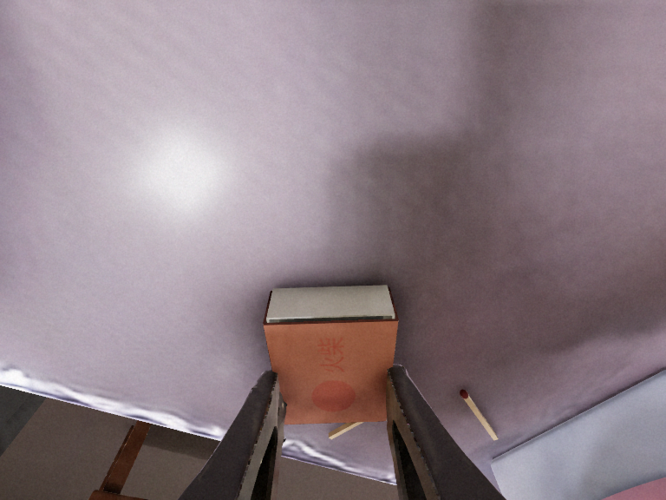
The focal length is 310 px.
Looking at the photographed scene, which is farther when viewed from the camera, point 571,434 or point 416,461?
point 571,434

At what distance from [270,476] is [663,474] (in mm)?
131

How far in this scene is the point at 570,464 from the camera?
127 millimetres

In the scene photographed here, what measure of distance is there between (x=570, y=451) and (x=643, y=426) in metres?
0.03

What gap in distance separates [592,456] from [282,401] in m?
0.12

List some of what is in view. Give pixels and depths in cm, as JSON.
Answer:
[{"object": "orange brown matchbox", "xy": [309, 328], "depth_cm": 8.2}, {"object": "wooden match", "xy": [479, 416], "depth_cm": 12.8}]

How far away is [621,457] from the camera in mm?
116

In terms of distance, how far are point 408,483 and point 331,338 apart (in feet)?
0.13

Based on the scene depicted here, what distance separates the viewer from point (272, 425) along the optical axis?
0.264 feet

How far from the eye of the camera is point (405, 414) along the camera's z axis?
0.241 feet

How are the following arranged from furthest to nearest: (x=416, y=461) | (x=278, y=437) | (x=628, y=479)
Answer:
(x=628, y=479), (x=278, y=437), (x=416, y=461)

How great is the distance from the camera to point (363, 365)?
90mm

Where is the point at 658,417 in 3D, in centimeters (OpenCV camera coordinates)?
(11.7, 6.0, 11.3)

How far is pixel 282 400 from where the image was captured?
96mm

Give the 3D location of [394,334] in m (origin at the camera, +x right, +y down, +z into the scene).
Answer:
(0.016, 0.023, 0.084)

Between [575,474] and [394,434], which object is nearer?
[394,434]

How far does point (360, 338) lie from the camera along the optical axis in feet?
0.28

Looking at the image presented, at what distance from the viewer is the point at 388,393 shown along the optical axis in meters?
0.09
